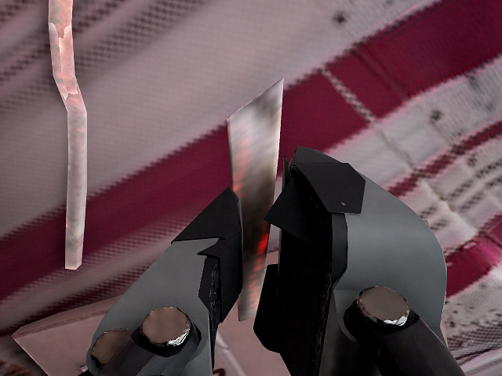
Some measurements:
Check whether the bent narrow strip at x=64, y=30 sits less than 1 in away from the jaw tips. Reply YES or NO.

NO

